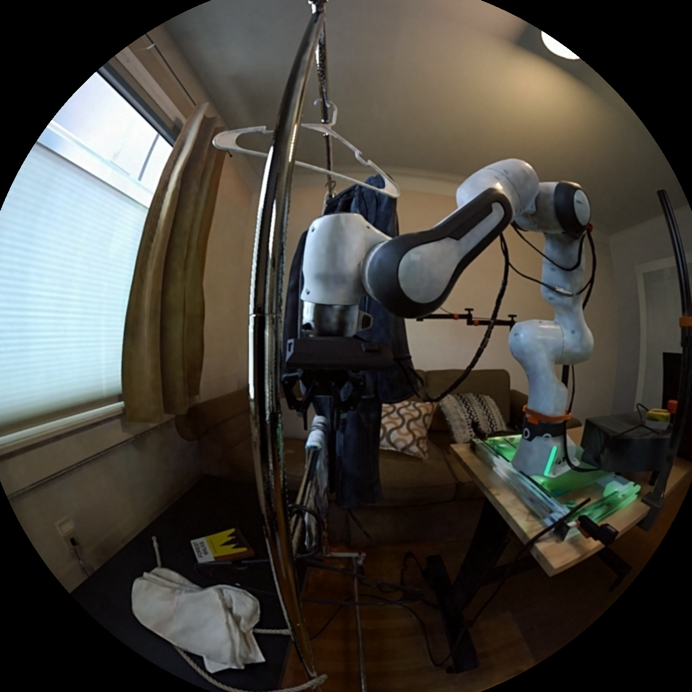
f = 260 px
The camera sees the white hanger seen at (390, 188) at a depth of 50 centimeters.
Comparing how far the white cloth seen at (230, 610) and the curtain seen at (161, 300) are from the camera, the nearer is the white cloth.
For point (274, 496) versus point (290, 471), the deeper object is point (290, 471).
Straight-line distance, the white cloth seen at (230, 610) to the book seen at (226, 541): 28 centimeters.
